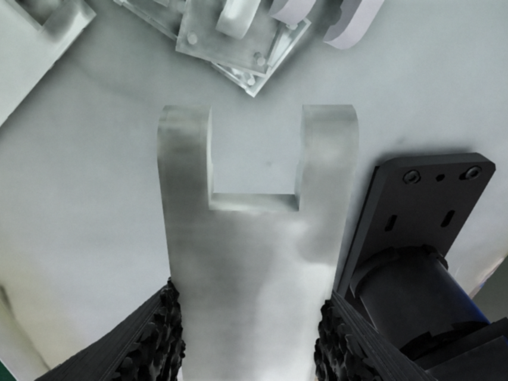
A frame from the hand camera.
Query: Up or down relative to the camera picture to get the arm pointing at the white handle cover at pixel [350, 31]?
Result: Up.
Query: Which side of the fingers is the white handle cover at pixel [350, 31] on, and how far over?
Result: 0.038 m right.
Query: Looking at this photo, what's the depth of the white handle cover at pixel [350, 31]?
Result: 0.130 m.
